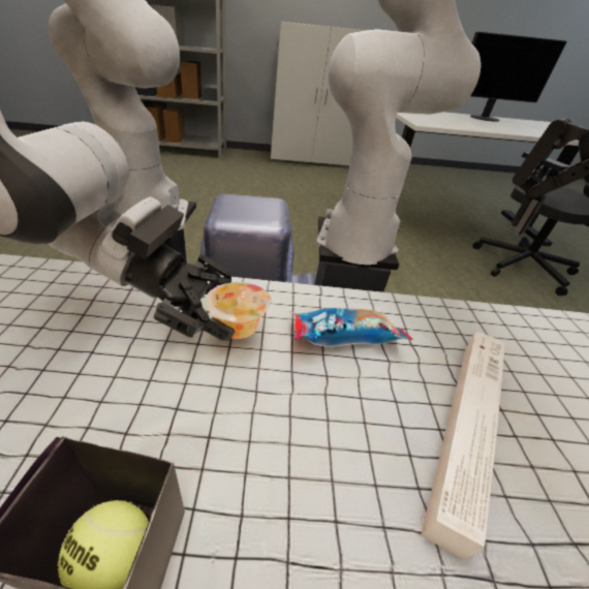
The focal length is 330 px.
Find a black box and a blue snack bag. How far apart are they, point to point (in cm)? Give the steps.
Black box: at (48, 486), depth ≈ 25.9 cm
Blue snack bag: at (378, 327), depth ≈ 50.3 cm
Difference across the image ≈ 35.3 cm
Depth difference = 50.3 - 25.9 = 24.4 cm
Total distance = √(difference across the image² + depth difference²) = √(35.3² + 24.4²) = 42.9 cm
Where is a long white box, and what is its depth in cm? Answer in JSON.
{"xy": [453, 486], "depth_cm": 32.9}
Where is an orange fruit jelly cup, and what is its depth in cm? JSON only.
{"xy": [229, 300], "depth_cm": 46.8}
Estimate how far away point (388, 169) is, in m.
0.605
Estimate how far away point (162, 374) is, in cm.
45.7
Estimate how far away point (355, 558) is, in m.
0.311
